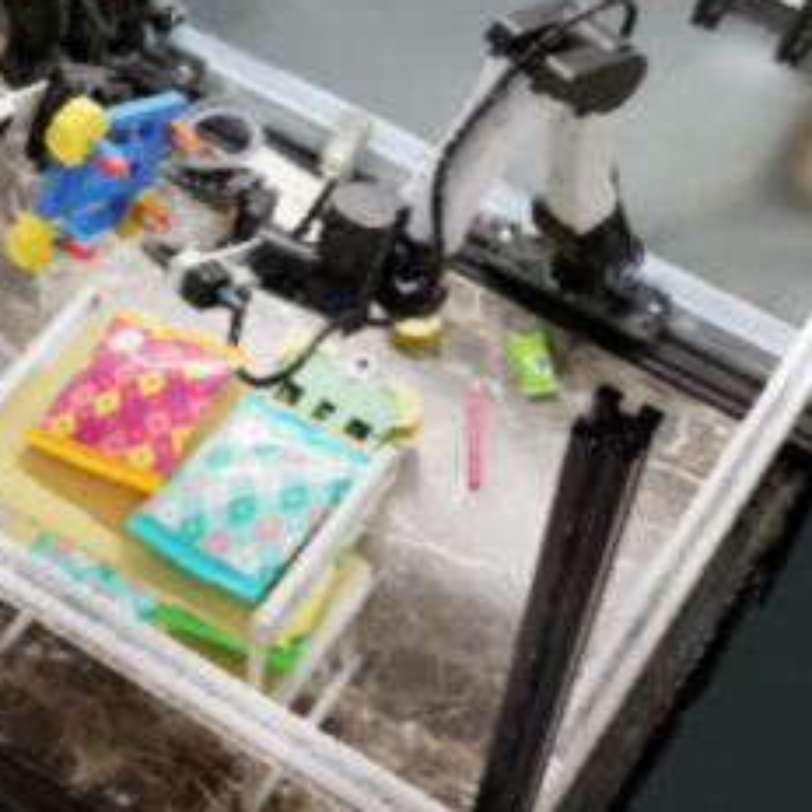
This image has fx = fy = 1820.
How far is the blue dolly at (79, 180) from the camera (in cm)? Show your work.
Actual size ≈ 19.3 cm
Edge pixels: (14, 260), (147, 98)
Size in pixels = sqrt((147 - 14)^2 + (260 - 98)^2) = 210 px
Distance = focal length * actual size / size in pixels = 1820 * 19.3 / 210 = 167.3 cm
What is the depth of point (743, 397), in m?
1.911
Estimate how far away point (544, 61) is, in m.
1.549
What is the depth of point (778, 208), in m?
2.054
